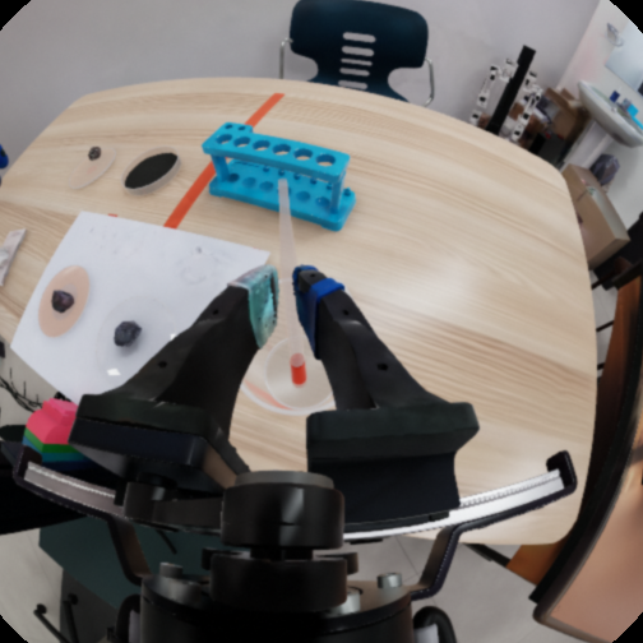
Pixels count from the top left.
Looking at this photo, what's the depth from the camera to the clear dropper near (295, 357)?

It's roughly 167 mm from the lens.

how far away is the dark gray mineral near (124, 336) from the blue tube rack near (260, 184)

212 mm or so.

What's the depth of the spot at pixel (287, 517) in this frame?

21 mm.

